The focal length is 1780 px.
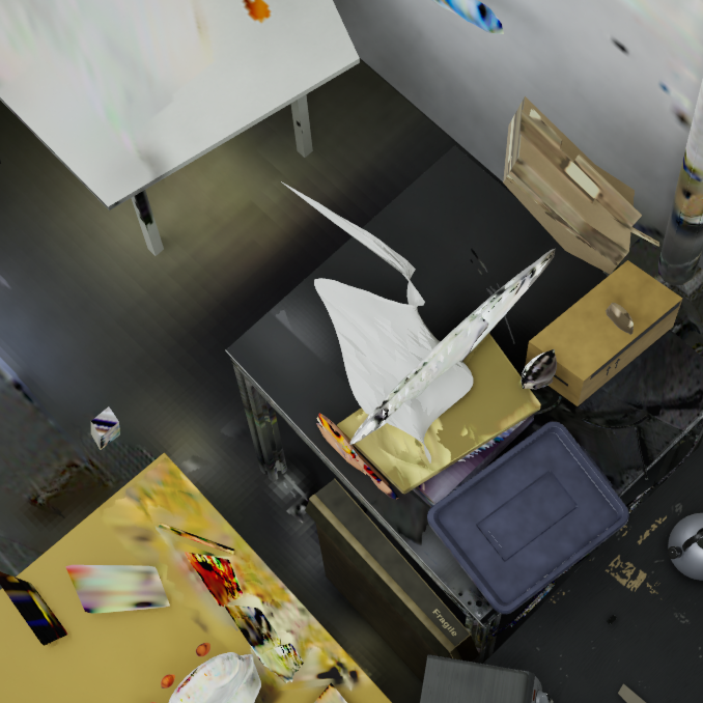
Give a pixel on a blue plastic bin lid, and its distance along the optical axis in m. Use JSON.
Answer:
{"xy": [524, 541], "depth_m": 3.523}

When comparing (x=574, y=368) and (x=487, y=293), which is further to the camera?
(x=487, y=293)

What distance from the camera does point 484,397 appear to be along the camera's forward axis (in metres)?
3.585

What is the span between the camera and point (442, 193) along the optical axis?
12.658 ft

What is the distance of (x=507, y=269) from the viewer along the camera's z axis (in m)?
3.787

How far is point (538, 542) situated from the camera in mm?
3524

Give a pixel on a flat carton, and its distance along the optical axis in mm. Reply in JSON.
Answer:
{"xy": [367, 565], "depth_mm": 3733}

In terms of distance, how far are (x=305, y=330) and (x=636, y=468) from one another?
2.436ft

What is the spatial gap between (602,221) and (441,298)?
394mm

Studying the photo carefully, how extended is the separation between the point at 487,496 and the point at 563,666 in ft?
1.220

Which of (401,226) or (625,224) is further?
(401,226)

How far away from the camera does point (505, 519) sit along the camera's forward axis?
3.529 m

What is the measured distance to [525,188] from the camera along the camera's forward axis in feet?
12.159

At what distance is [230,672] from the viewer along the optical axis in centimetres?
339.4

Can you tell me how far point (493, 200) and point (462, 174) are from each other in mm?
90

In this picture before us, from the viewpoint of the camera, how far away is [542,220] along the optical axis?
375.6 cm

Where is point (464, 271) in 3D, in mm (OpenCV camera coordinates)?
(239, -171, 3789)

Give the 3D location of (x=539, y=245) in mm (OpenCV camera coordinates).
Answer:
(401, -227, 3805)
